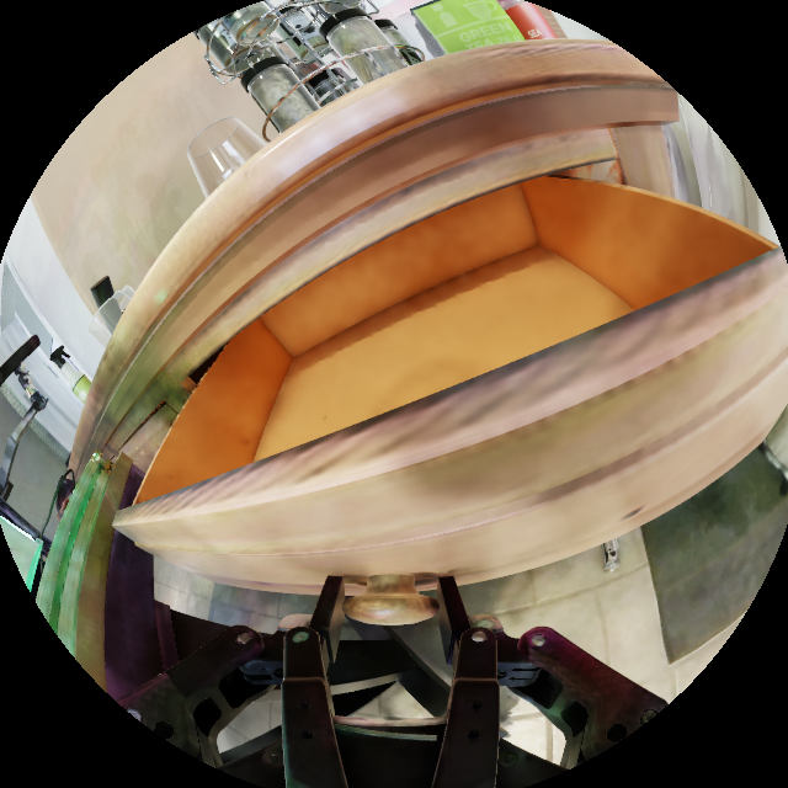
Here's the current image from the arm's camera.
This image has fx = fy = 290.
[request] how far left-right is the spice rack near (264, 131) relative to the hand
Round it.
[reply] left: 11 cm
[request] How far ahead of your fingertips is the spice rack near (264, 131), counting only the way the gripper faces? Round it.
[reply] around 4 cm
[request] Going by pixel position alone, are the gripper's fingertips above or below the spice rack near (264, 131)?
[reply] below
